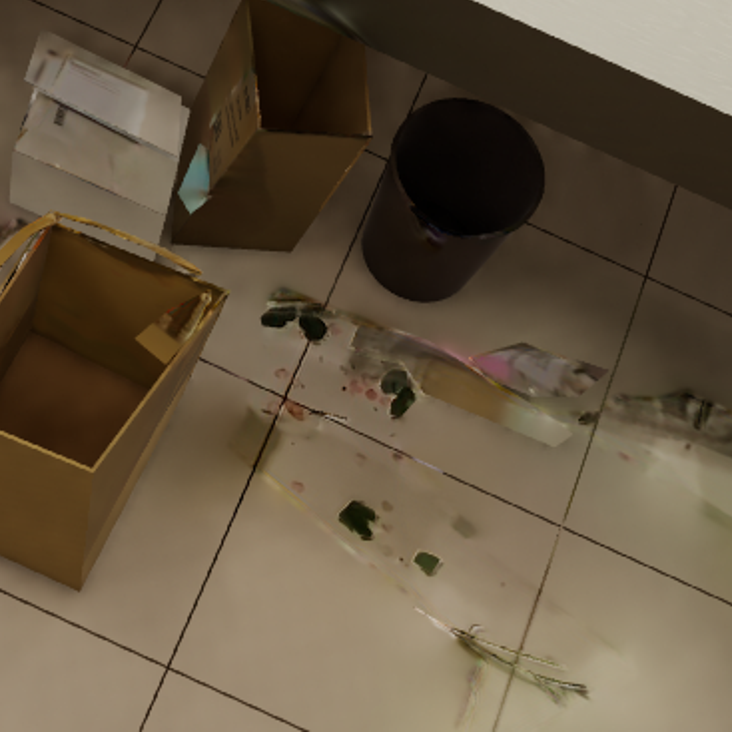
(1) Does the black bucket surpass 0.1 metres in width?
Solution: Yes
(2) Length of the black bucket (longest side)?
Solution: Looks like 0.37 metres.
